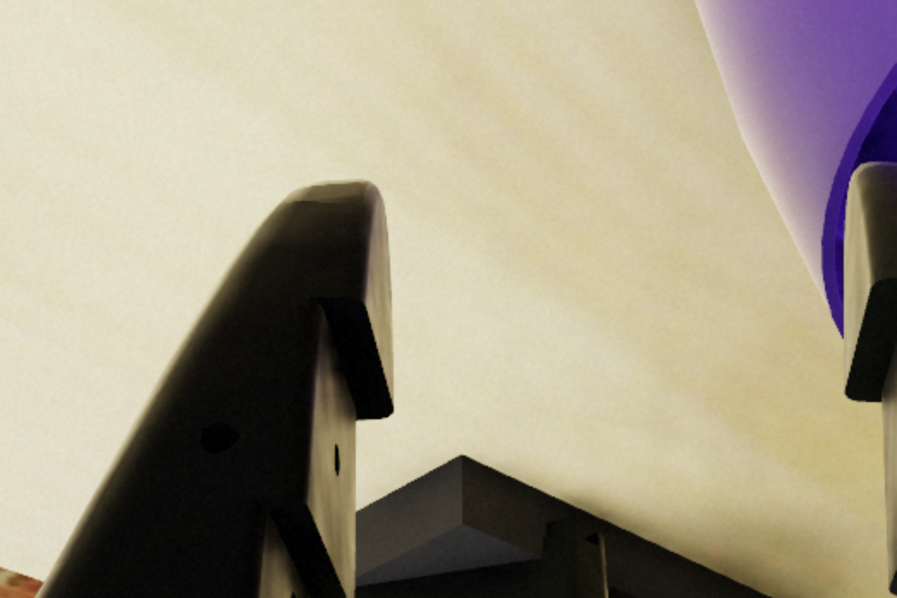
The lateral offset of the surface at column 535, row 253 from the gripper fingertips is 0.8 centimeters to the left.
The axial distance from the jaws to the surface at column 36, row 143 is 5.6 centimeters.
To line the gripper up with the surface at column 494, row 332, it needs to move 1.5 centimeters to the left.
The off-center distance of the surface at column 36, row 143 from the gripper centerline is 5.8 centimeters to the left.
